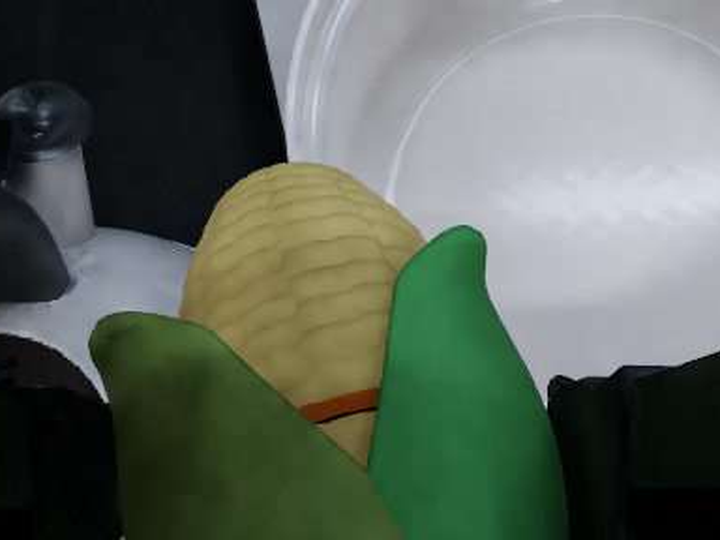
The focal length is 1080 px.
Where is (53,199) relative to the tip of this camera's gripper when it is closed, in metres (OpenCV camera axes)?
(-0.059, -0.031, 0.094)

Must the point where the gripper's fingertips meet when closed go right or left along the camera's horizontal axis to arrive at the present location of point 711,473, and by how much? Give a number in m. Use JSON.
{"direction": "right", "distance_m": 0.028}

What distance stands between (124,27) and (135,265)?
0.097m

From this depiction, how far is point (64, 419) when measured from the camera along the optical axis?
9.6 centimetres

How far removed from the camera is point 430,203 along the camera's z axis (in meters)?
0.231

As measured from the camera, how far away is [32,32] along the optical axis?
29.4 cm

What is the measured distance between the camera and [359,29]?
0.200 meters

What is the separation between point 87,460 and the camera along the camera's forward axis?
0.107 m

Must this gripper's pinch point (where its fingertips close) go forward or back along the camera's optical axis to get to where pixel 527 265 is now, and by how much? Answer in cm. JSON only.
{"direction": "forward", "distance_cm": 10.1}

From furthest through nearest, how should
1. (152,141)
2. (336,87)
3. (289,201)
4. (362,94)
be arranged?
(152,141) > (362,94) > (336,87) > (289,201)

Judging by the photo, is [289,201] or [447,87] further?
[447,87]

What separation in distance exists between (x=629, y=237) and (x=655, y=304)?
0.049 ft

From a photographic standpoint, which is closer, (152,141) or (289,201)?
(289,201)

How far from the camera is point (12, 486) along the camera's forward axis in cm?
9.1

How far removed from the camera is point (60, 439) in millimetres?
99

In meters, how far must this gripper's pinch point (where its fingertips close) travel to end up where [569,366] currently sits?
0.106

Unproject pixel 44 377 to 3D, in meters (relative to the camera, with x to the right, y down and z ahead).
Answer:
(-0.077, 0.026, 0.266)

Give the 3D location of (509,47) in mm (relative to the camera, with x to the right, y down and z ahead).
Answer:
(33, -49, 238)

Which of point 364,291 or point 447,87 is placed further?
point 447,87

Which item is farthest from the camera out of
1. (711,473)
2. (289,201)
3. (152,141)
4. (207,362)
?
(152,141)

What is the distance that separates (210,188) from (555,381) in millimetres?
172

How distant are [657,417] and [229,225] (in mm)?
54

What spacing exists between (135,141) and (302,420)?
19.8 cm

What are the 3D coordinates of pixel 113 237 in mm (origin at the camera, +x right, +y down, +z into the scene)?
(-53, -7, 231)

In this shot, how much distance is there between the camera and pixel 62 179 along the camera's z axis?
0.218m

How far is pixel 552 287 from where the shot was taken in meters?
0.224

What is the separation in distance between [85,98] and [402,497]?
0.707 feet
